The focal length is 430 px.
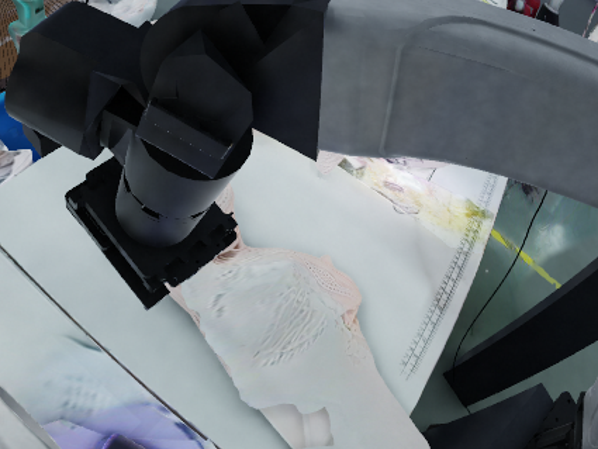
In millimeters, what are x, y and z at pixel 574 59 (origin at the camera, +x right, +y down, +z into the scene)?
(93, -54, 116)

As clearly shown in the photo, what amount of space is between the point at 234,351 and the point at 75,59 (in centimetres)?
27.5

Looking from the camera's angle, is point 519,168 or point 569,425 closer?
point 519,168

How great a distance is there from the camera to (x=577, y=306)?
0.864 meters

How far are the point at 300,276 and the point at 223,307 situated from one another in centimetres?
8.0

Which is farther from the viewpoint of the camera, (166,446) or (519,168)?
(166,446)

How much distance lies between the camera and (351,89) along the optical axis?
129 mm

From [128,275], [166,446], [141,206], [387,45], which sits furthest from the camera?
[166,446]

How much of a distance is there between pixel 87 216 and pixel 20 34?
493 mm

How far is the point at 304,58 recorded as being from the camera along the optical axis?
124 mm

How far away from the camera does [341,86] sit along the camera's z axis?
0.129 metres

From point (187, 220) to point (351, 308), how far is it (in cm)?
25.1

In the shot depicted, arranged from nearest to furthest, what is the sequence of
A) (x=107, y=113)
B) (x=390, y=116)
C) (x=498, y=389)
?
1. (x=390, y=116)
2. (x=107, y=113)
3. (x=498, y=389)

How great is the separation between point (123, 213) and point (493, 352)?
3.821 ft

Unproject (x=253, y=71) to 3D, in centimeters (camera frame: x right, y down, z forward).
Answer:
(-1.3, -4.9, 13.1)

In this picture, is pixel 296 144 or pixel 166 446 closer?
pixel 296 144

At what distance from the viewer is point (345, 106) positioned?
0.134 metres

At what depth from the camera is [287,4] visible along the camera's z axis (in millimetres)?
122

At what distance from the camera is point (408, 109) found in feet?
0.441

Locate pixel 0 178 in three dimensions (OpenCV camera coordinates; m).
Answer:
(-0.373, -0.068, 0.449)

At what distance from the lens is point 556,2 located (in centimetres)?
78.5

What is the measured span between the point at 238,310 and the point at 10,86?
27.1cm

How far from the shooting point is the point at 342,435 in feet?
1.212
